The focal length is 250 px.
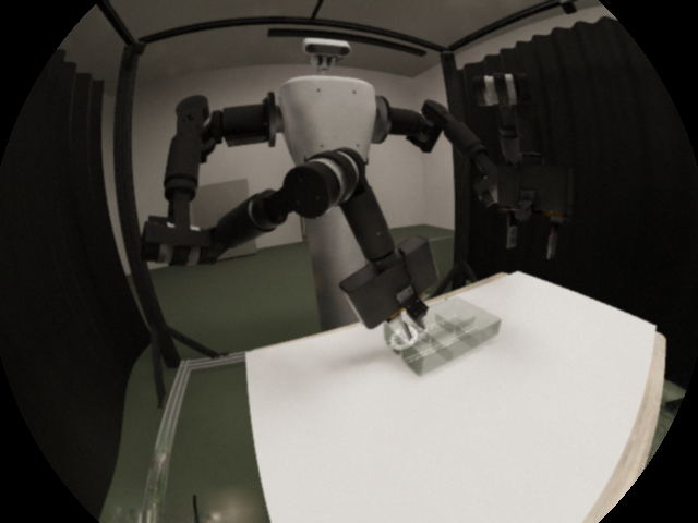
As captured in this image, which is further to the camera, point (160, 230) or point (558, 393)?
point (160, 230)

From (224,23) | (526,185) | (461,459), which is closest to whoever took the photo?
(461,459)

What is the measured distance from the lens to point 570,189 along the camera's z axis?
0.27 metres

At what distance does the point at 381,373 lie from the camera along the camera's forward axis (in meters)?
0.36

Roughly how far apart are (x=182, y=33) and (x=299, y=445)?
5.774ft

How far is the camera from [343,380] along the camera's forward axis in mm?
346

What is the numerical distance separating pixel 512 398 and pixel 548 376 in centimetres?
8.5

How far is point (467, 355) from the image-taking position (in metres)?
0.36

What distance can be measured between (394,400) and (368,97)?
75.2 centimetres

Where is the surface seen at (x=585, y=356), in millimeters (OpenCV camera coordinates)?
(417, 168, 275)

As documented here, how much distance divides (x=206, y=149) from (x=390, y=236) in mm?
637

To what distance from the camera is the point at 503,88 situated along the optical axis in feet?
0.94

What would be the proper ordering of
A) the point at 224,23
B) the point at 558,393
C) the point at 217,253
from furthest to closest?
the point at 224,23, the point at 217,253, the point at 558,393

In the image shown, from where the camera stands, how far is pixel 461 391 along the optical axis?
0.960 feet

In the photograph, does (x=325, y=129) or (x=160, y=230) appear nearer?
(x=160, y=230)

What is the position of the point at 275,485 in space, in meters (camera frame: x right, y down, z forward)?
(-0.078, 0.236, 0.179)

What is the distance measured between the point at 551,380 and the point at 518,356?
0.08m

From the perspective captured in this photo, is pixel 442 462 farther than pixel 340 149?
No

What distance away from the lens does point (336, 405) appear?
0.977 feet

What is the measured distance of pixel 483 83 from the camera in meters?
0.30

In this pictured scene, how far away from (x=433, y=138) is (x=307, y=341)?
0.81 metres

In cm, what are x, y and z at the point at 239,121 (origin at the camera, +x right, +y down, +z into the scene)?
(-30.1, -38.5, 56.4)

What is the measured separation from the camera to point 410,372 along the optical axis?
1.150 ft
